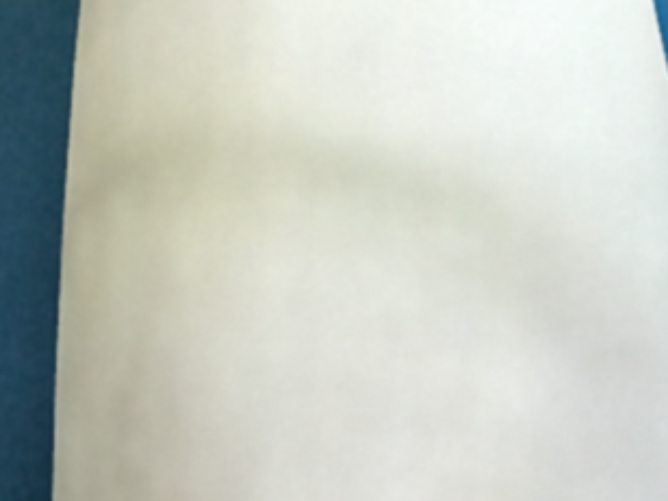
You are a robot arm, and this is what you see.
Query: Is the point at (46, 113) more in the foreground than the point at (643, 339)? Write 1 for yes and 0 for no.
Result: 0
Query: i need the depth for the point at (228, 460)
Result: ~9.9 cm
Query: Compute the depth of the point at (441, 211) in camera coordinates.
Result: ~9.9 cm
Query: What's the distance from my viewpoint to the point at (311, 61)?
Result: ~10.4 cm
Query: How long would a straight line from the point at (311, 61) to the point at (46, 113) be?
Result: ~5.5 cm
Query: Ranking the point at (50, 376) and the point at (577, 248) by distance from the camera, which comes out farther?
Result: The point at (50, 376)
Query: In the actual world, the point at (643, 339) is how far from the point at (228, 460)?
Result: ~2.7 cm
